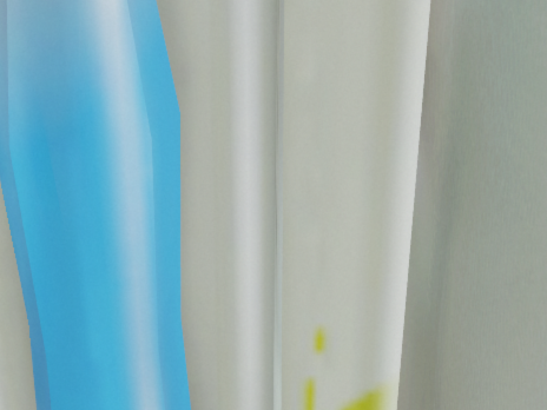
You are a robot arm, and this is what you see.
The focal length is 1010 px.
[request] How far does the camera sit from the spot at x=308, y=395?
[reply] 0.080 meters
[request] Depth reading at the spot at x=346, y=196?
[reply] 0.072 meters
[request] What's the depth to the spot at x=292, y=114?
[reply] 0.068 meters
[request] The spot at x=330, y=361 — depth?
[reply] 0.079 meters
[request] What's the camera's distance to the spot at x=358, y=190?
[reply] 0.072 meters
[request] Camera distance of the spot at x=402, y=237?
[reply] 0.074 meters
[request] What's the length of the vector from the spot at x=402, y=237 to the spot at x=308, y=395?
[reply] 0.016 meters
[request] From the spot at x=330, y=361, how far is the spot at x=292, y=114?
[reply] 0.021 meters
